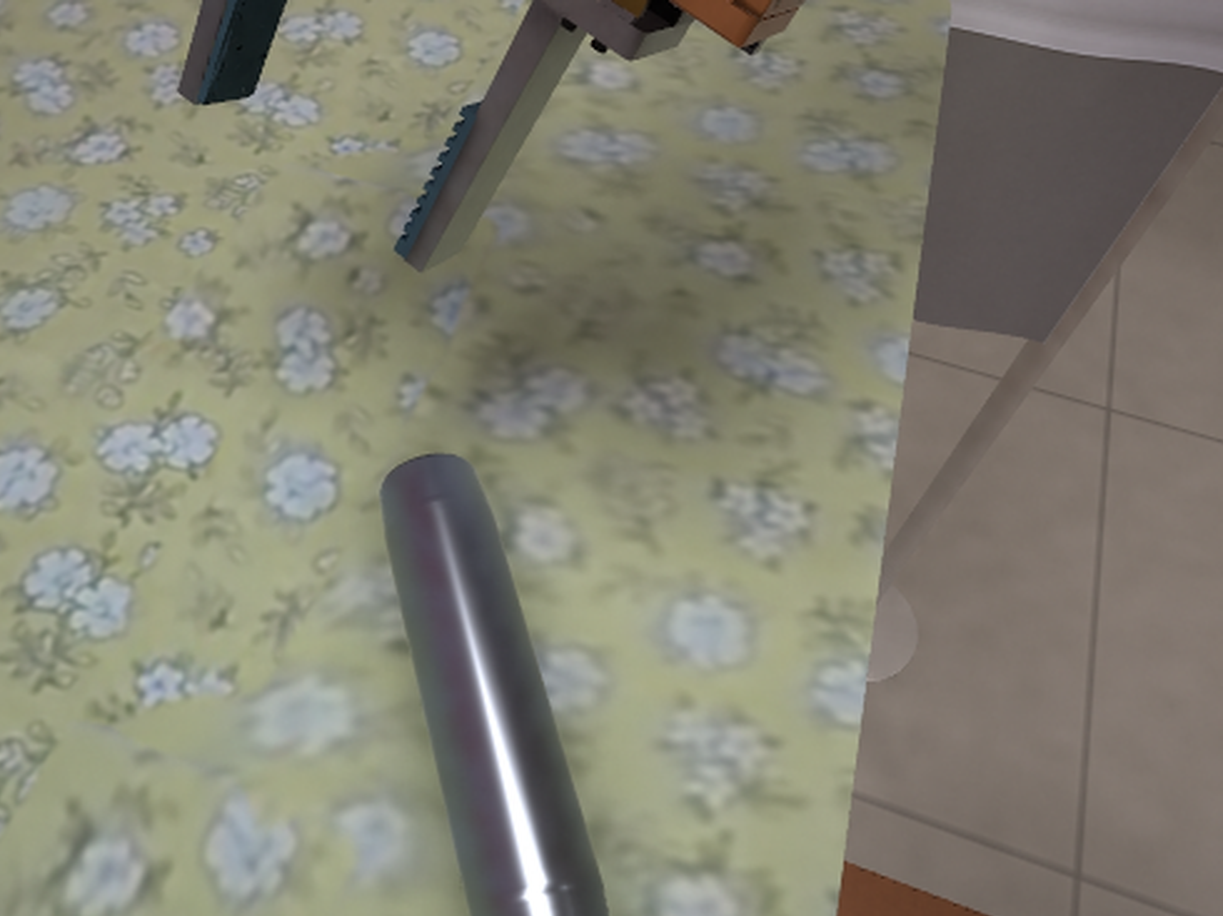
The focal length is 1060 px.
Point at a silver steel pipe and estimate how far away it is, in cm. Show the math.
Position in the image: (453, 595)
Edge pixels: (429, 737), (551, 707)
Size in pixels = √((551 - 429)² + (737 - 707)²) = 126 px
Actual size ≈ 3.1 cm
Distance from the camera = focal length · actual size / size in pixels = 1060 · 3.1 / 126 = 26.1 cm
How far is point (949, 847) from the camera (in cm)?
100.8
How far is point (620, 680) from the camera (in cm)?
29.8
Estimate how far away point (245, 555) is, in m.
0.319
